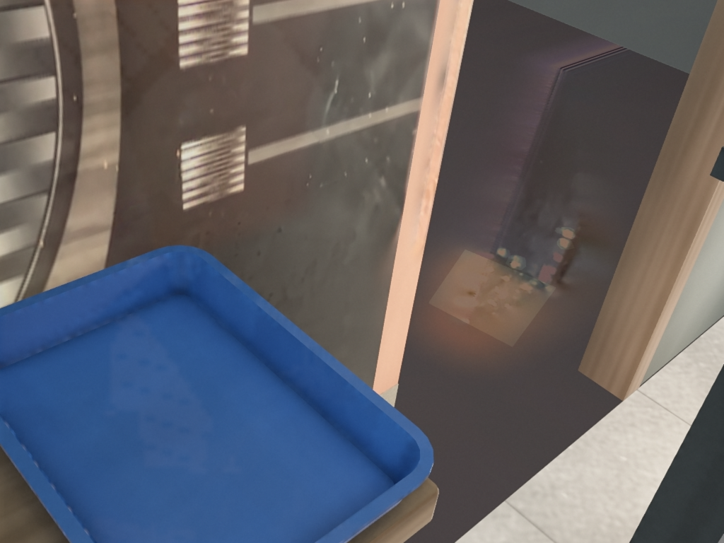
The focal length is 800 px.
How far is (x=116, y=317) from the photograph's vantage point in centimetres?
50.8

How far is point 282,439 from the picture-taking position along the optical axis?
445mm

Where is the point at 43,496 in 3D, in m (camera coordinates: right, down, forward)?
(-0.145, 0.102, 0.365)

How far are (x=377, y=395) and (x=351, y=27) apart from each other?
1.163 ft

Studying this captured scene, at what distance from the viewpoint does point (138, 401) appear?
456 mm

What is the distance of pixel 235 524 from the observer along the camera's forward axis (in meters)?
0.398

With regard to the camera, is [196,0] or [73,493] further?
[196,0]

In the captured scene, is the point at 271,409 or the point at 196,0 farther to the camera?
the point at 196,0

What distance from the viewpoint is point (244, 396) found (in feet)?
1.535

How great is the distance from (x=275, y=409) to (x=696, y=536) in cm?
25.8

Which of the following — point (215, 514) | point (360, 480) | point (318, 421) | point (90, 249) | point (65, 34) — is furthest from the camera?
point (90, 249)

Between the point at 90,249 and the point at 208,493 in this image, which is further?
the point at 90,249

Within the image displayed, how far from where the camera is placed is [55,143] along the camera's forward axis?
53.1cm

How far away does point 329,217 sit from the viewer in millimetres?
778

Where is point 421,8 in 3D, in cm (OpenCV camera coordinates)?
(5.3, -23.5, 71.7)

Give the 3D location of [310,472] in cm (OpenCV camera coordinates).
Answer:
(-2.8, 10.7, 42.9)

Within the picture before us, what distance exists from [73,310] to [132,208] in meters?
0.137

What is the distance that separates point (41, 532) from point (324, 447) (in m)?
0.148

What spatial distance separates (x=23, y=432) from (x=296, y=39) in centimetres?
36.1

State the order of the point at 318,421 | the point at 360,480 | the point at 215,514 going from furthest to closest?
the point at 318,421, the point at 360,480, the point at 215,514

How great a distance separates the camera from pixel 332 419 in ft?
1.504

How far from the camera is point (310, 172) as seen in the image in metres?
0.725

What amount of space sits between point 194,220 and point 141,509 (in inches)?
11.91
